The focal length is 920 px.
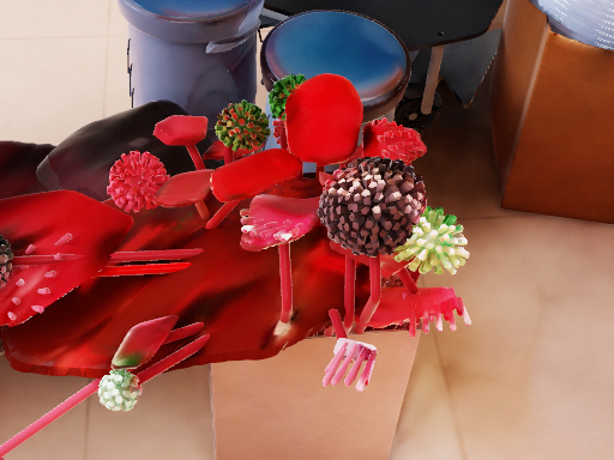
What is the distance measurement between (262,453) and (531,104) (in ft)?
2.475

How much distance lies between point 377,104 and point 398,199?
0.464 metres

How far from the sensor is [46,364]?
119.4 cm

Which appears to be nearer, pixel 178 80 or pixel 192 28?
pixel 192 28

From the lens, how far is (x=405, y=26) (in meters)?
1.669

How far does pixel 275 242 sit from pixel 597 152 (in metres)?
0.851

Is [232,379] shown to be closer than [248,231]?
No

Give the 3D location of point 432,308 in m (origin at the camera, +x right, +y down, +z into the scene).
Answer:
(0.161, 0.101, 1.184)

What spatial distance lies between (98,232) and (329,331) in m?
0.337

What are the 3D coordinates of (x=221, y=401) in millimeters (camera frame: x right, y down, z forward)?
(-119, 238, 1274)

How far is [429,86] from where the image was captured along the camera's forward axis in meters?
1.744

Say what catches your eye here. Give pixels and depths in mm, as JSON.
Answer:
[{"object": "dark brown spiky ball", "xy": [374, 207], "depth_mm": 1017}, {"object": "red rounded paddle", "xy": [282, 167], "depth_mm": 1227}]

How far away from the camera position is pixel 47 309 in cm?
125.1

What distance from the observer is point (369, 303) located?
1096 mm

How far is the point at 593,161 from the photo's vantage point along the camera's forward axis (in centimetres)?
168.5

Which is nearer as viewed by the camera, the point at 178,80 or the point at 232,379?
the point at 232,379

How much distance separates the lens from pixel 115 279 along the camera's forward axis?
124.7 centimetres

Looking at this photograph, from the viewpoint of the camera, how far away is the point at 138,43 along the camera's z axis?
5.069 ft
